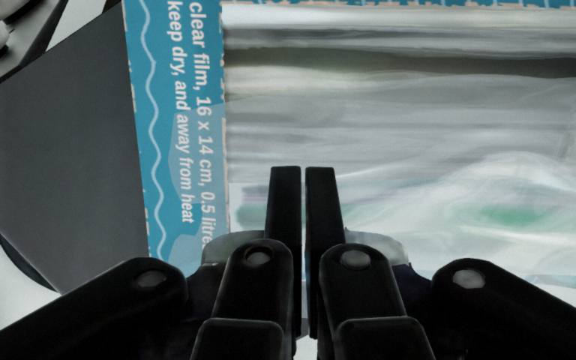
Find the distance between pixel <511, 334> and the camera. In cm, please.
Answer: 10.4 centimetres
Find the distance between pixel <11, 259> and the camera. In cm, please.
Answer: 57.0 centimetres
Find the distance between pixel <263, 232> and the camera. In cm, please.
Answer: 13.6 centimetres
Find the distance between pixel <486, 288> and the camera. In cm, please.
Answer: 11.0 centimetres
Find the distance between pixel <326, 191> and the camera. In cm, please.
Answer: 14.6 centimetres
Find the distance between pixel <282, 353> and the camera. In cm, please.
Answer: 9.6 centimetres
